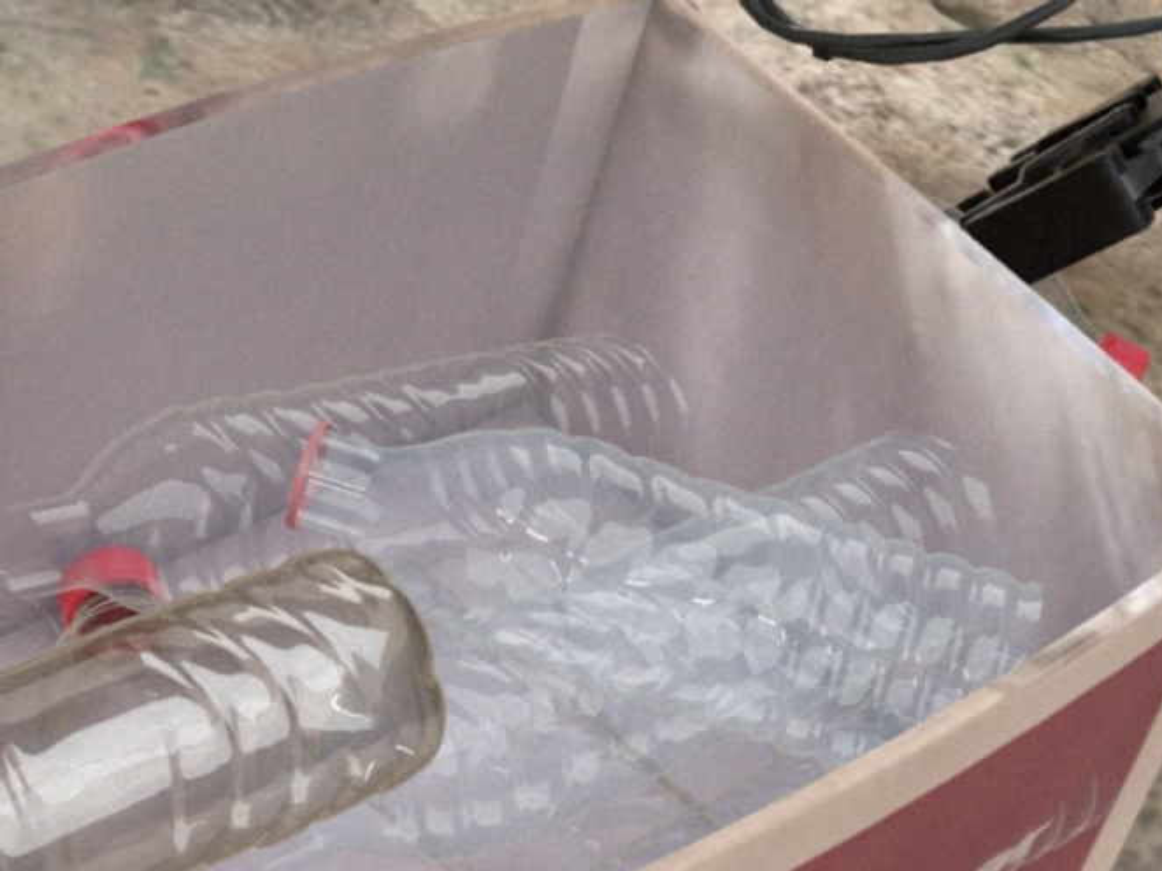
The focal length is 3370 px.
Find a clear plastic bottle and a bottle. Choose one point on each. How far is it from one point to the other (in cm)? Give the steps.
Clear plastic bottle: at (162, 775), depth ≈ 79.5 cm
Bottle: at (520, 515), depth ≈ 85.8 cm
Gap in the image plane ≈ 10.4 cm
Depth gap = 85.8 - 79.5 = 6.3 cm
Total distance = sqrt(gap in the image plane^2 + depth gap^2) = sqrt(10.4^2 + 6.3^2) = 12.2 cm
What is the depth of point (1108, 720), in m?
0.900
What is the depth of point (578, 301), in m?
1.078
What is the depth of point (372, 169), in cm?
97.5
